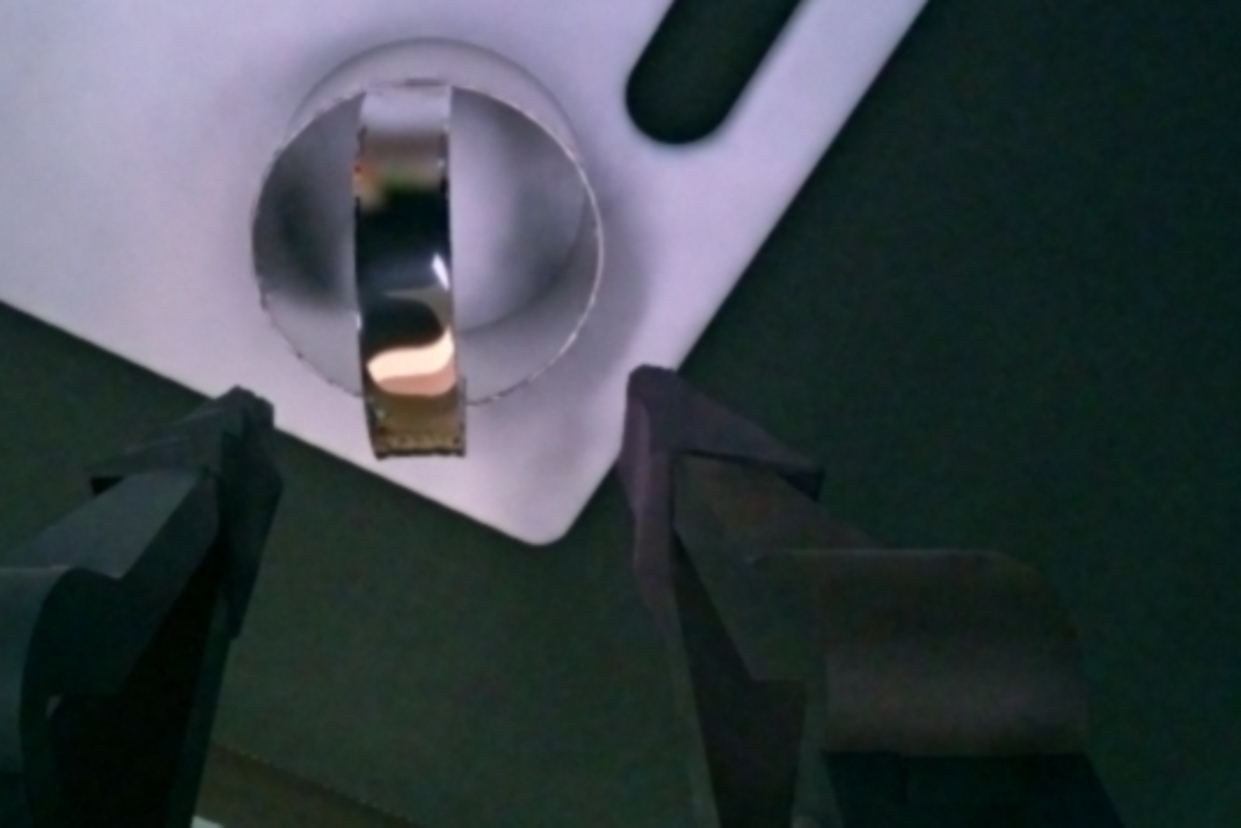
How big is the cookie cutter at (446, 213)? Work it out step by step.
True span: about 6.8 cm
Opposite edges: (299, 361), (558, 102)
Span in pixels = sqrt((558 - 299)^2 + (361 - 102)^2) = 366 px
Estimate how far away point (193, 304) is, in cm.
27.9
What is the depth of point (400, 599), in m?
0.322
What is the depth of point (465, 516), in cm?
31.2
